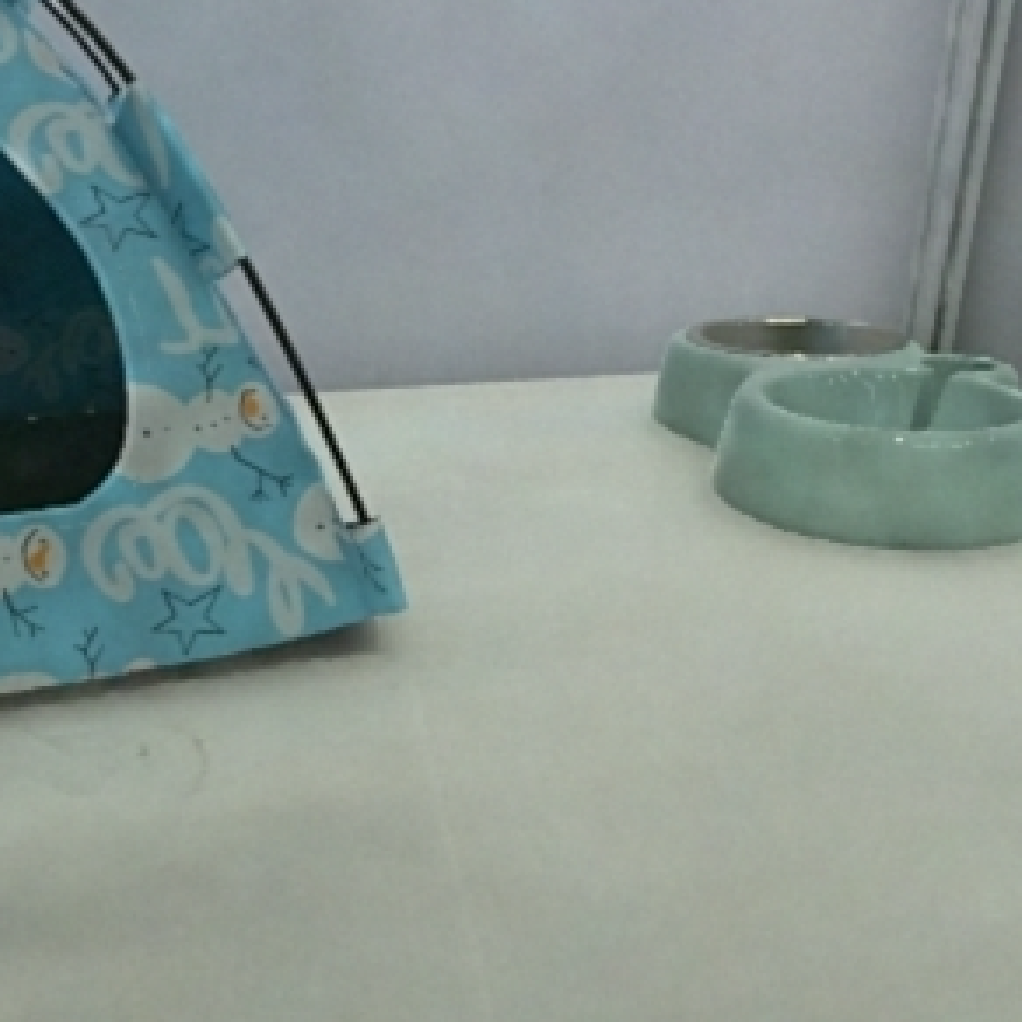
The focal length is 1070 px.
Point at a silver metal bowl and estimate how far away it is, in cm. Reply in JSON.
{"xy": [862, 344], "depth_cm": 68.6}
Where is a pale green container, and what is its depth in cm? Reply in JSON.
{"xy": [988, 439], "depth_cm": 46.1}
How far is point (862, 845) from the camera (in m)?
0.285
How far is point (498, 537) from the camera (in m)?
0.498
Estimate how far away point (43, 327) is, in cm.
64.1
